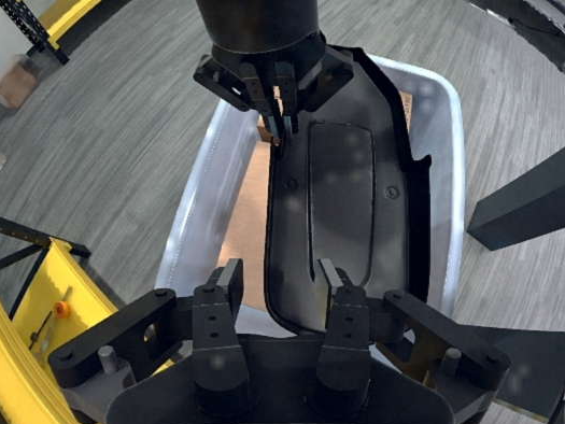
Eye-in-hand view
What's the z-distance of the small carton at pixel x=1, y=88 from the camera? Answer: 1.032 meters.
the depth at the surface at x=255, y=12? Answer: 0.131 meters.
Tell me how far into the scene the surface at x=242, y=234 sits, measured from the camera. Answer: 0.509 meters.
Camera-to-surface at x=214, y=271 range? Answer: 0.142 meters.
distance from camera to the surface at x=537, y=214? Answer: 0.604 meters.
How far from the camera would you say the surface at x=133, y=312 is? Answer: 0.089 meters.
Tell me the distance between the small carton at pixel x=1, y=88 and the surface at x=537, y=214. Answer: 2.476 meters.
